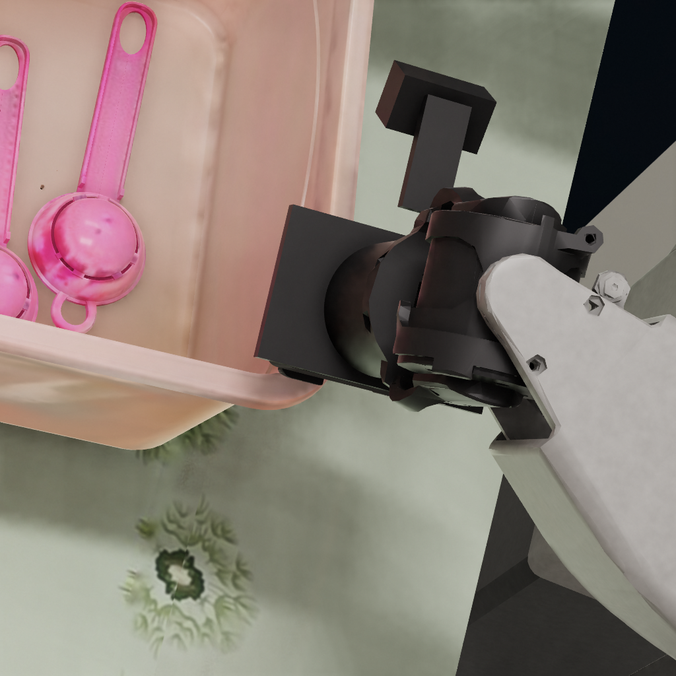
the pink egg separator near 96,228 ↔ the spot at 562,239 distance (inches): 16
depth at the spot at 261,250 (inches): 46
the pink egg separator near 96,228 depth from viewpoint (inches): 47
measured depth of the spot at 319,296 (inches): 39
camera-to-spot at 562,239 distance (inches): 34
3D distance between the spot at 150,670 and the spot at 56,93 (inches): 12
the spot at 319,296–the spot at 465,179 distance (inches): 16
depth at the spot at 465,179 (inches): 54
